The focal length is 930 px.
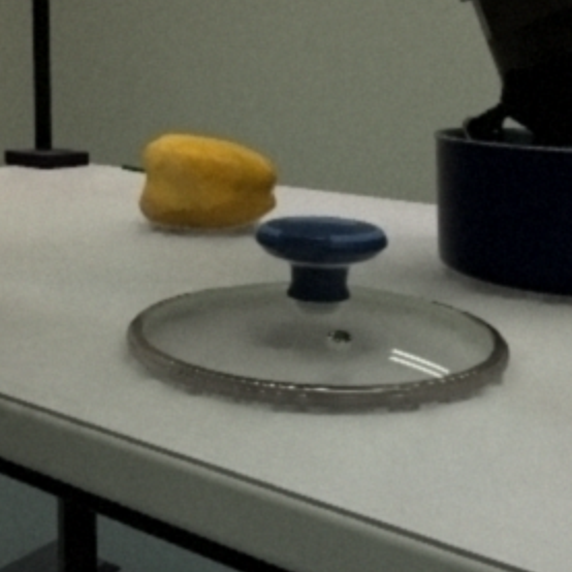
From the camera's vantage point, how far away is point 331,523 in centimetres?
27.1

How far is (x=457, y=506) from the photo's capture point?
27.4cm

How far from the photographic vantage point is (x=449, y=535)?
0.256 meters

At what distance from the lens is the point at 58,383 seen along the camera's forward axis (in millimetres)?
362

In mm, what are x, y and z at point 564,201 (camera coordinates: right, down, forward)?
(150, -46, 502)

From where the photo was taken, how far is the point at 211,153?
2.199 feet

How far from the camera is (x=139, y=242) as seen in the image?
643 millimetres

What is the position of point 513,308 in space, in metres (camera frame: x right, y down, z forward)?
(0.123, 0.012, 0.505)

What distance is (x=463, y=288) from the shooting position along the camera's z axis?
54.8 centimetres

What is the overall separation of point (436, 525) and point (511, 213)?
29.0cm

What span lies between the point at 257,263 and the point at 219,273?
1.57 inches

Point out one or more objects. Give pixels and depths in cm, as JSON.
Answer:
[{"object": "clear glass lid", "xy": [275, 337], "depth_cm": 37.5}, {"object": "blue saucepan", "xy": [564, 219], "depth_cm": 50.5}, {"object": "yellow bell pepper", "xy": [174, 195], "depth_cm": 67.3}]

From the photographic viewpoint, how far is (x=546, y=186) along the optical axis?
503mm
